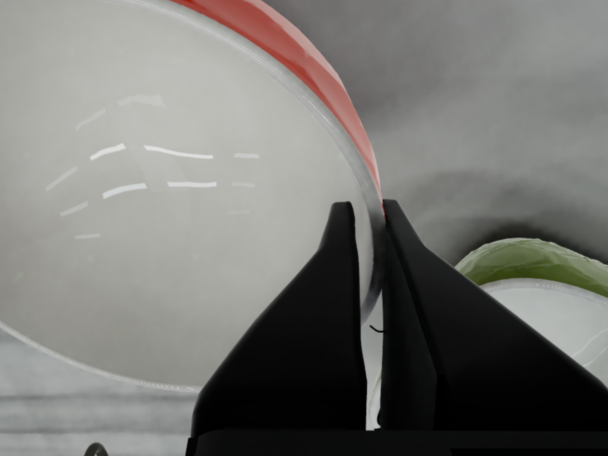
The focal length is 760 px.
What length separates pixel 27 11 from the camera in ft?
0.550

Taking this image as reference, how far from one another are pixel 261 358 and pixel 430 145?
159 millimetres

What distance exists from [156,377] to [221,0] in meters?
0.106

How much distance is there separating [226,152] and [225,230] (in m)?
0.022

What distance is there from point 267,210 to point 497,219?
0.316 ft

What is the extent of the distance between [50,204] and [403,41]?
11.2 cm

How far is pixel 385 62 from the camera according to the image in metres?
0.234

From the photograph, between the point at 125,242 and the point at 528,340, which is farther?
the point at 125,242

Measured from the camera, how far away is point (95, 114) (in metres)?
0.205

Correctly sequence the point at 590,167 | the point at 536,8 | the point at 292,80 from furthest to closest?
1. the point at 590,167
2. the point at 536,8
3. the point at 292,80

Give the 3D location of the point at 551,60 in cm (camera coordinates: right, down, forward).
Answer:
(7.3, -5.0, 22.7)

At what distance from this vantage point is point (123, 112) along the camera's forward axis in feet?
0.677

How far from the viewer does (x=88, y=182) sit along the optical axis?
212 mm

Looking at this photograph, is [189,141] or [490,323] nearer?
[490,323]

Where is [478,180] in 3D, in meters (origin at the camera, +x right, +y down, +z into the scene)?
(0.059, -0.016, 0.257)

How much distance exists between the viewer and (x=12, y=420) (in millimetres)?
383

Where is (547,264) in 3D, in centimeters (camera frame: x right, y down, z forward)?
(7.3, 1.1, 22.8)

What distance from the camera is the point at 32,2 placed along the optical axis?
16.5 centimetres

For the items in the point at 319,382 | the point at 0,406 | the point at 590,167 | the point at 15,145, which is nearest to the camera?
the point at 319,382

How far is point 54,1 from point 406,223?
3.57 inches

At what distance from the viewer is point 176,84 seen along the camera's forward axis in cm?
19.9

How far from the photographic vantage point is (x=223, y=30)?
0.419 feet

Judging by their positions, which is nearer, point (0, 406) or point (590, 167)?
point (590, 167)
